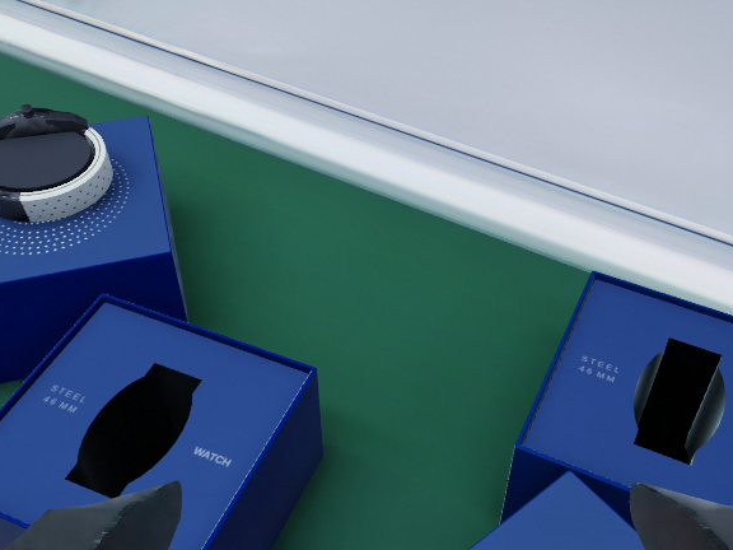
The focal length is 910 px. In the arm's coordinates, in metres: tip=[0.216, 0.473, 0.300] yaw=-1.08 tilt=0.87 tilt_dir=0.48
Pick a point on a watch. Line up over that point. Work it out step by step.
Watch: pixel (28, 162)
Where the gripper would land: below the picture
Offset right in the picture: about -0.198 m
Offset up in the picture: about 0.283 m
Picture right, in the arm's axes = (cos(yaw), sin(yaw)) = (cos(-1.08), sin(-1.08)) = (0.471, -0.882)
Picture up, in the arm's axes = (-sin(yaw), cos(yaw)) = (0.882, 0.471)
Move = offset right * picture right + offset up * picture up = -0.198 * (0.471, -0.882) + 0.283 * (0.882, 0.471) = (0.156, 0.308) m
Target = tip + move = (0.216, 0.473) + (0.156, 0.308) = (0.372, 0.781) m
Length of the move = sqrt(0.156^2 + 0.308^2) = 0.345 m
Lined up before the move (within 0.02 m)? 0.345 >= 0.02, so no
